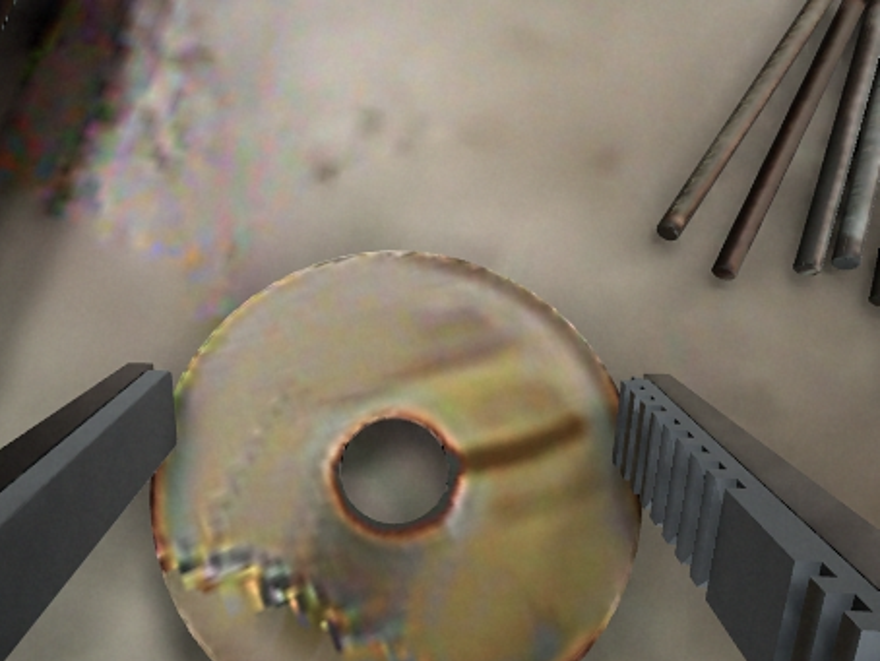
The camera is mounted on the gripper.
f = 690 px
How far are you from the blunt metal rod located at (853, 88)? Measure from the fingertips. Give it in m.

0.109

